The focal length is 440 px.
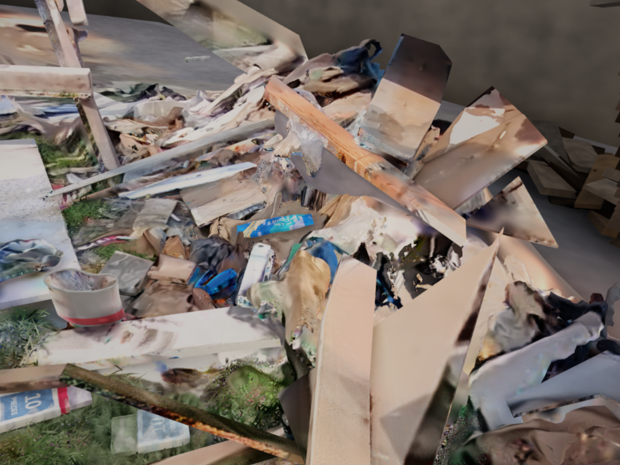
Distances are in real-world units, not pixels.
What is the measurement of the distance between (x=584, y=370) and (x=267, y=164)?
27.92 inches

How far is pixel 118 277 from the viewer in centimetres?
80.1

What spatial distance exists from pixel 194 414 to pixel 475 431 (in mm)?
333

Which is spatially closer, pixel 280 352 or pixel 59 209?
pixel 280 352

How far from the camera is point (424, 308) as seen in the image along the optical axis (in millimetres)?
624

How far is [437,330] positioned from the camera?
1.961ft

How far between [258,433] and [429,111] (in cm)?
71.3

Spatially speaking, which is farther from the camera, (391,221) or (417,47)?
(417,47)

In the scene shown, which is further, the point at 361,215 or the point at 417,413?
the point at 361,215

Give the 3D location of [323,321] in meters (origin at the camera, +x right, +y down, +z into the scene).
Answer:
(0.018, 0.120, 0.596)

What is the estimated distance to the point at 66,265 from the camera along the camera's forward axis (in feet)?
2.623

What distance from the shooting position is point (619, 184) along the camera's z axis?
1.343 meters

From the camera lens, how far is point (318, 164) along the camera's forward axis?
853 mm

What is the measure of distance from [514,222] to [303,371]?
0.508m

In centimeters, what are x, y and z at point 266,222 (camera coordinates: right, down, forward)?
(-8.7, -2.0, 90.2)

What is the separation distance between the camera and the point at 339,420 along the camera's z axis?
0.491m

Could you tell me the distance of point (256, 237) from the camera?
34.83 inches
